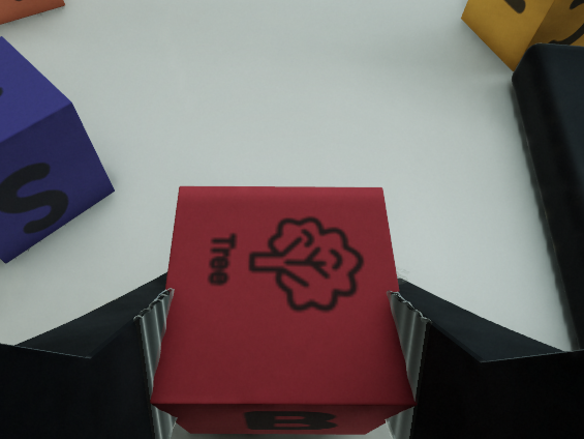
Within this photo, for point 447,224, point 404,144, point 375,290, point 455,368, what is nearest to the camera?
point 455,368

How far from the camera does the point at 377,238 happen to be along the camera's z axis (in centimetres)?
10.0

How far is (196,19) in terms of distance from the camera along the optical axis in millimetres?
249

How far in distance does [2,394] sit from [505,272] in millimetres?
169

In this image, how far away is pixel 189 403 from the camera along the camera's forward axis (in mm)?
80

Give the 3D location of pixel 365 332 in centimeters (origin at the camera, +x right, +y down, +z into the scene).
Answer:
(1.4, 2.2, 8.8)

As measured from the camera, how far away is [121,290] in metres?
0.16

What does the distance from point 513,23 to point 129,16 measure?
0.673ft

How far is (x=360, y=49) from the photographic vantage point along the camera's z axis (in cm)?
24.0

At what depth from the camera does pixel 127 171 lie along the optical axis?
0.618ft

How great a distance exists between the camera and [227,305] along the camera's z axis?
9.0cm

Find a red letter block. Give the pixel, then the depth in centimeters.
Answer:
(246, 340), 8.6 centimeters

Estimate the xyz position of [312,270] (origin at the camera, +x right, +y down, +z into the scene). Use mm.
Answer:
(4, 11, 95)

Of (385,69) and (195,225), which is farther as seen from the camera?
(385,69)

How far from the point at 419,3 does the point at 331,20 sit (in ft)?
0.18

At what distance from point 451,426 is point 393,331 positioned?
0.070ft

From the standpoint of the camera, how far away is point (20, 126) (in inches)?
5.27

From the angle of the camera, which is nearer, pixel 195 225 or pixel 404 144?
pixel 195 225
